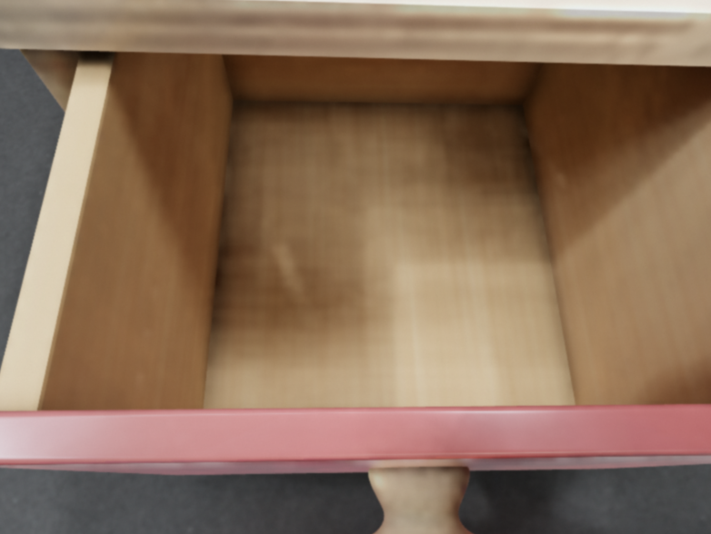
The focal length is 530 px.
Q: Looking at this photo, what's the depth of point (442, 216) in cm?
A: 16.6
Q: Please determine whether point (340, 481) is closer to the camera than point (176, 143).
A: no
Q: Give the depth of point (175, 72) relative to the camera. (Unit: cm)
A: 11.3
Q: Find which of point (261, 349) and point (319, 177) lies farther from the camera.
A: point (319, 177)
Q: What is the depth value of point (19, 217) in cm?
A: 17.6
